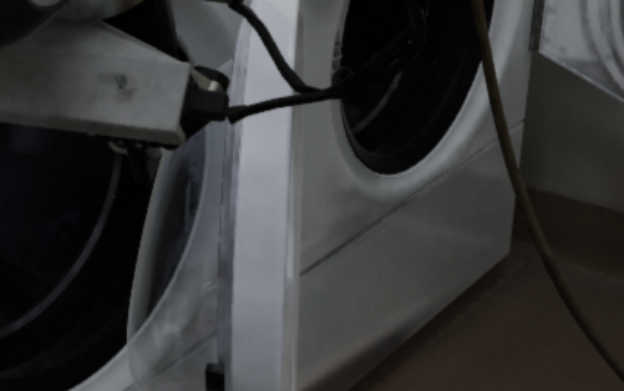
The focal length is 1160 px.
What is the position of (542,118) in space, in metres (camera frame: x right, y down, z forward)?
(0.421, -0.142, 2.199)

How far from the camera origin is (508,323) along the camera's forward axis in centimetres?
205.9

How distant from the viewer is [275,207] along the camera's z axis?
0.850 metres

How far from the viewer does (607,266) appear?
223.0 centimetres

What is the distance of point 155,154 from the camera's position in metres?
0.723

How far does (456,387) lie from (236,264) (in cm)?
111.5

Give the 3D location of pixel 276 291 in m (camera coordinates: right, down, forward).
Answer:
(-0.026, 0.070, 0.842)

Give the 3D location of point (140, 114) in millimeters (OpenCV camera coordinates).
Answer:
(-82, -39, 548)

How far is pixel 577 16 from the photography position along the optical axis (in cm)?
190.9

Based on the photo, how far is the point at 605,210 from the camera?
7.192ft

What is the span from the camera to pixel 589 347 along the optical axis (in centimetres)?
200.3

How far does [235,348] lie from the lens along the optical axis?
33.20 inches

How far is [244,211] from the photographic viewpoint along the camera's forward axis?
84.6 cm
